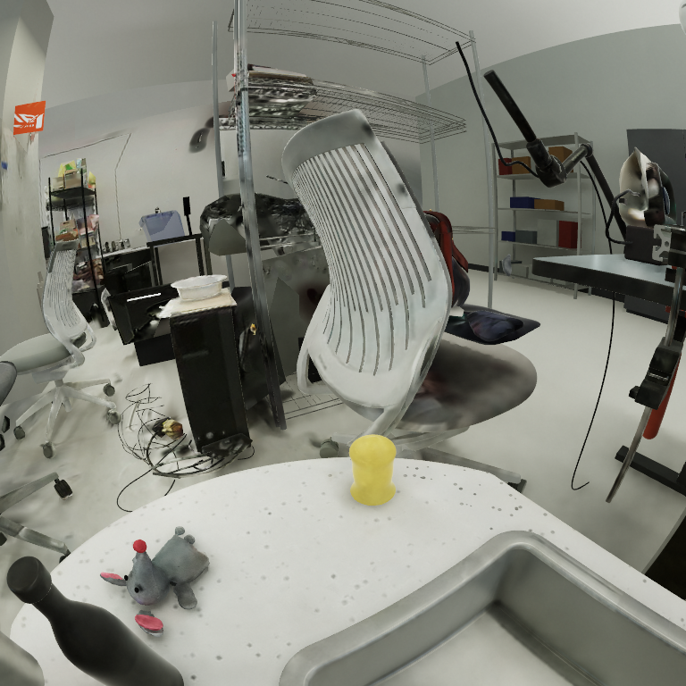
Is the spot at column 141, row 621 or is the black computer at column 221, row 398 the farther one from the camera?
Of the spot at column 141, row 621 and the black computer at column 221, row 398, the one farther from the camera is the black computer at column 221, row 398.

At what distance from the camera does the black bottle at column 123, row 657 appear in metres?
Relative to the camera, the black bottle at column 123, row 657 sits at a depth of 0.071 m.

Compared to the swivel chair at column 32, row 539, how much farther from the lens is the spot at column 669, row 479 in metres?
From the camera, the spot at column 669, row 479 is more distant than the swivel chair at column 32, row 539 by 0.150 m.

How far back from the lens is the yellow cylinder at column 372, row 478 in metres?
The estimated depth of the yellow cylinder at column 372, row 478 from the camera is 0.224 m.

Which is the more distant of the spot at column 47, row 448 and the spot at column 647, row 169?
Seen from the camera, of the spot at column 47, row 448 and the spot at column 647, row 169 the further one is the spot at column 47, row 448.

